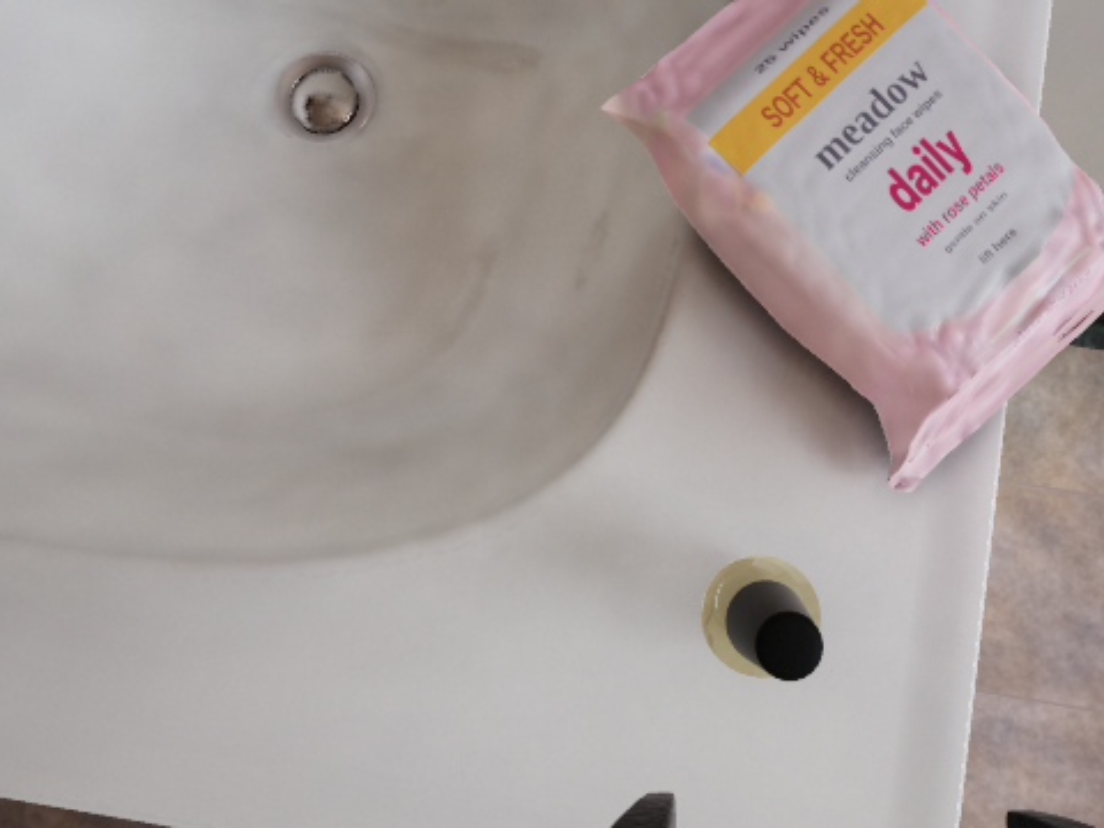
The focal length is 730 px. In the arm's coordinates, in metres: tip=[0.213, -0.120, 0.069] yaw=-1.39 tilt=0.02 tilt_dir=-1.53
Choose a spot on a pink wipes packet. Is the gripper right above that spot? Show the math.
Pink wipes packet: at (868, 244)
Spot straight below the gripper: (759, 691)
Gap right in the picture: about 0.028 m
Gap up in the picture: about 0.129 m
Picture right, in the arm's axes = (cos(yaw), sin(yaw)) = (cos(-1.39), sin(-1.39)) = (0.180, -0.984)
Picture up, in the arm's axes = (-sin(yaw), cos(yaw)) = (0.984, 0.180)
Move = gap right * picture right + gap up * picture up = 0.028 * (0.180, -0.984) + 0.129 * (0.984, 0.180) = (0.132, -0.004) m
Goal = tip + move = (0.213, -0.120) + (0.132, -0.004) = (0.345, -0.124) m
Distance to move = sqrt(0.132^2 + (-0.004)^2) = 0.132 m
Lined up (within 0.02 m)? 0.132 >= 0.02, so no
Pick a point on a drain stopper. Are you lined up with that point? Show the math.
Drain stopper: at (332, 95)
Spot straight below the gripper: (759, 691)
Gap right in the picture: about -0.197 m
Gap up in the picture: about 0.274 m
Picture right, in the arm's axes = (cos(yaw), sin(yaw)) = (cos(-1.39), sin(-1.39)) = (0.180, -0.984)
Picture up, in the arm's axes = (-sin(yaw), cos(yaw)) = (0.984, 0.180)
Move = gap right * picture right + gap up * picture up = -0.197 * (0.180, -0.984) + 0.274 * (0.984, 0.180) = (0.234, 0.243) m
Goal = tip + move = (0.213, -0.120) + (0.234, 0.243) = (0.447, 0.123) m
Distance to move = sqrt(0.234^2 + 0.243^2) = 0.337 m
Lined up (within 0.02 m)? 0.337 >= 0.02, so no
